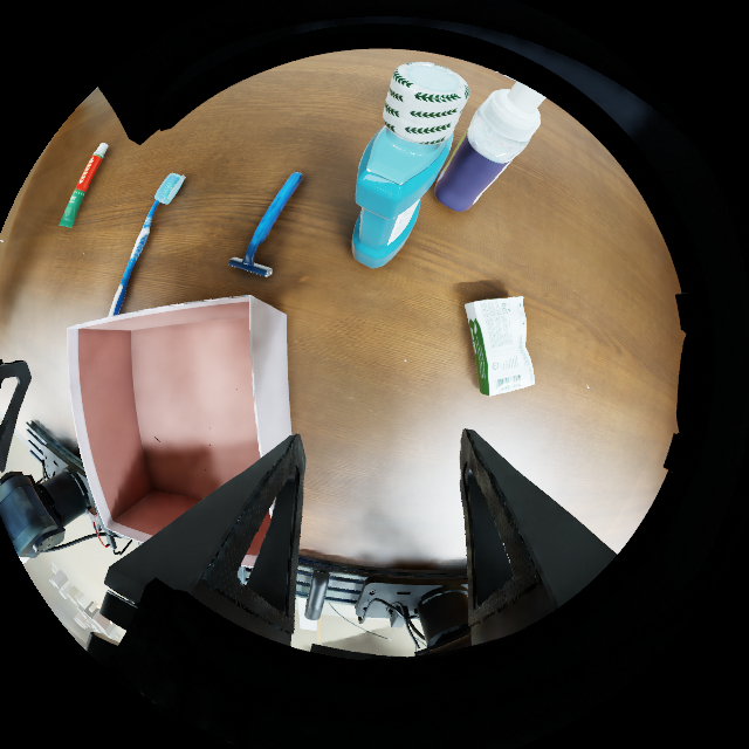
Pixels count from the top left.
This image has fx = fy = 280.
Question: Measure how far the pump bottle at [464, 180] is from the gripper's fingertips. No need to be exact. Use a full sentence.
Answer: Distance from the claw tips to the pump bottle at [464, 180] is estimated at 22 centimeters.

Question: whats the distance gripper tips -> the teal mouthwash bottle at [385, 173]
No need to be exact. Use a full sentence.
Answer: The distance separating the teal mouthwash bottle at [385, 173] from the fingertips is 12 centimeters.

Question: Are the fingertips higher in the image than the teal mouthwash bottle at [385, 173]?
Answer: No.

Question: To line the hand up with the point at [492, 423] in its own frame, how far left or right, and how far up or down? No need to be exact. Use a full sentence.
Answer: To center the point at [492, 423] on the tool axis, the gripper moves 11 centimeters right and 9 centimeters down.

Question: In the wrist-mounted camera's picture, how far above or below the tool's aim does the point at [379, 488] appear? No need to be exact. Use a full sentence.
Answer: The up/down move of the end effector in its own frame that lines it up with the point at [379, 488] is 14 centimeters down.

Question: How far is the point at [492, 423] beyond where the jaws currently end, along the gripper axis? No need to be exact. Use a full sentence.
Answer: The remaining forward travel before the fingers are even with the point at [492, 423] is 13 centimeters.

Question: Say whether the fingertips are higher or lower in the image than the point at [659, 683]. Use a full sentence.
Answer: In the image, the fingertips appear higher than the point at [659, 683].

